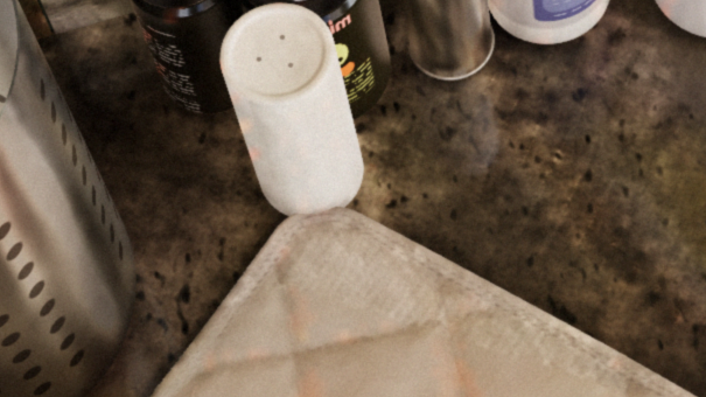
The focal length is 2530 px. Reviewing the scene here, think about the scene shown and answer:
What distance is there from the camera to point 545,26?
34.45 inches

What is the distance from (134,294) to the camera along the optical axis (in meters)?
0.865

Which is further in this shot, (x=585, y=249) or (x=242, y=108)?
(x=585, y=249)

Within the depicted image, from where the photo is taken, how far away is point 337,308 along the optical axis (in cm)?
84.7

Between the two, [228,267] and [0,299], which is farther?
[228,267]

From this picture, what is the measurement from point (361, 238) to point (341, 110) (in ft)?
0.189

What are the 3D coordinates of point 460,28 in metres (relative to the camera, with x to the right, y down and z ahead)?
(0.036, -0.057, 0.856)

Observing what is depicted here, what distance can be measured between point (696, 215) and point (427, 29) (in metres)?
0.111

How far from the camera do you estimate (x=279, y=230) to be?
2.834ft

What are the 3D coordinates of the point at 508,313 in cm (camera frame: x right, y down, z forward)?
(5.2, 3.8, 84.3)

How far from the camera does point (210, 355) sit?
33.34 inches

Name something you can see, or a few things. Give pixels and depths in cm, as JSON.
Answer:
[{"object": "white shaker", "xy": [291, 69], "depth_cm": 79.4}]

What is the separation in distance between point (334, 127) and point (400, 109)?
0.070 m

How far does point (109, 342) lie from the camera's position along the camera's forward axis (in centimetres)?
84.6

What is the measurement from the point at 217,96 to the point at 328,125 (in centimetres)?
7.5

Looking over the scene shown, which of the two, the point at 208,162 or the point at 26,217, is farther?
the point at 208,162

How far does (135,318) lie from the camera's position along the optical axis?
0.864 meters

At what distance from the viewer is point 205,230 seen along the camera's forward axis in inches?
34.43
